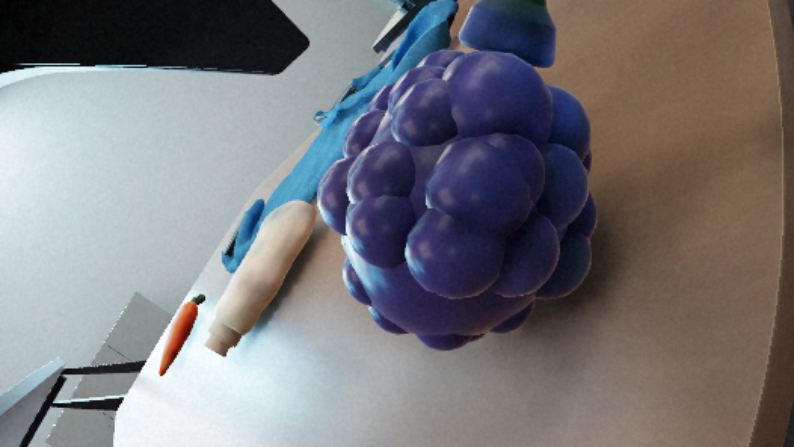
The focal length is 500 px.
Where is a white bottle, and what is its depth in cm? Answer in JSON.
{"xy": [260, 289], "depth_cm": 25.4}
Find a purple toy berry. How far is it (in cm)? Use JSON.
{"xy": [447, 213], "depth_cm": 6.5}
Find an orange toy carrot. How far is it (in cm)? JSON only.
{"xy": [190, 313], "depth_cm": 47.3}
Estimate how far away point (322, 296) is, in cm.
20.8
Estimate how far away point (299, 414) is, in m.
0.15
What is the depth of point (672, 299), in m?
0.06
